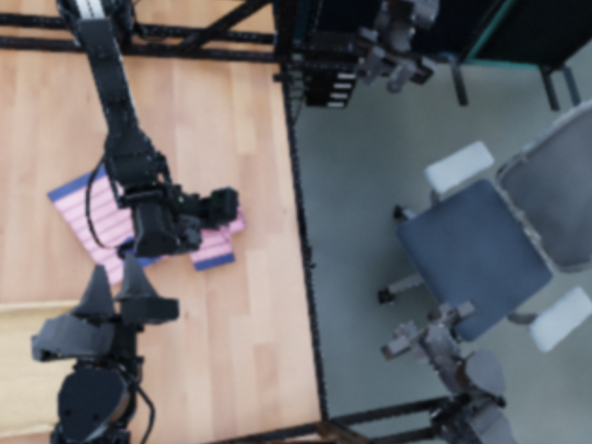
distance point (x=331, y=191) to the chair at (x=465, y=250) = 0.74 metres.
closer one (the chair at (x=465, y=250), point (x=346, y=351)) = The chair at (x=465, y=250).
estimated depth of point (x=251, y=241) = 0.95 metres.
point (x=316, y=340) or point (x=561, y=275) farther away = Point (x=561, y=275).
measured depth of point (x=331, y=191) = 2.04 metres.
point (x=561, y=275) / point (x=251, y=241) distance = 1.87 metres.
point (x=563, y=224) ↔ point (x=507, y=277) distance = 0.27 metres.
